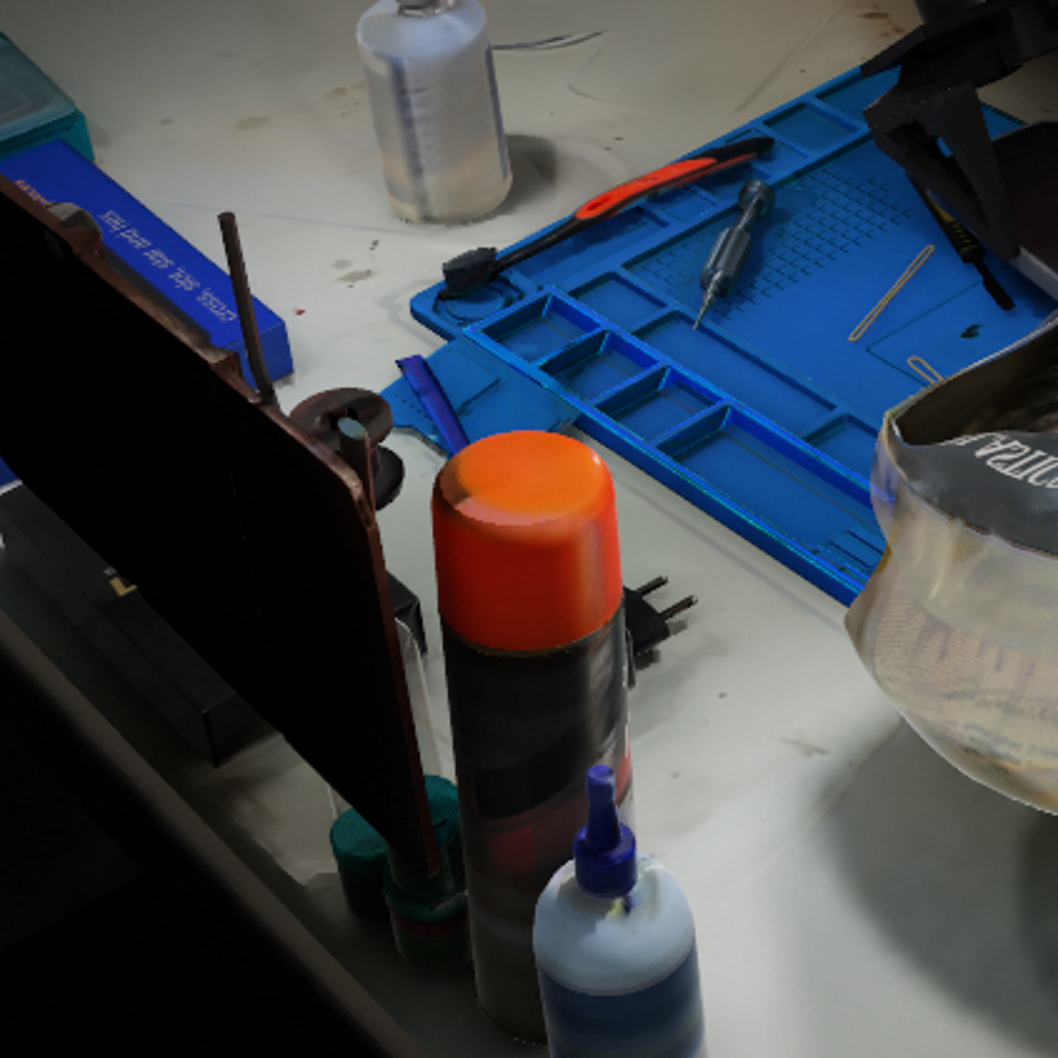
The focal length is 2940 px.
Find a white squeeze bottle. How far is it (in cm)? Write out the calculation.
Position in the image: (448, 166)
Endpoints: (417, 5), (454, 222)
Apparent span = sqrt((454 - 417)^2 + (222 - 5)^2) = 220 px
Physical span: about 10.3 cm
Depth = focal length * physical span / apparent span = 2940 * 10.3 / 220 = 137.6 cm
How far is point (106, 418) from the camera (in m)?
0.976
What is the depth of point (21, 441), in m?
1.066
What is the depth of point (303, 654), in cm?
91.6
